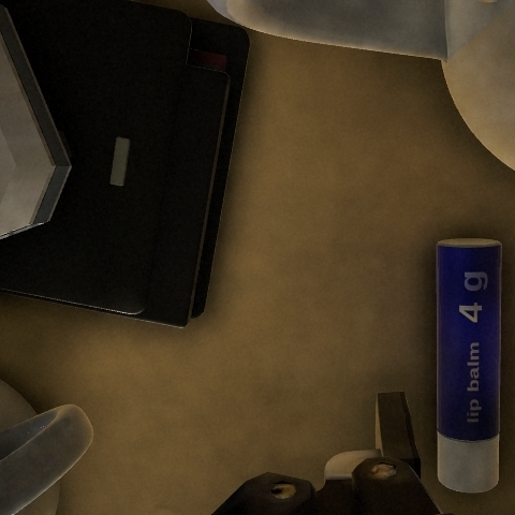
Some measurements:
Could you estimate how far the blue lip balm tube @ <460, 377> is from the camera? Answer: 17.0 cm
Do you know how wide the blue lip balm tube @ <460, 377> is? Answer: 1.7 cm
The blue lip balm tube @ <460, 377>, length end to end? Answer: 4.8 cm
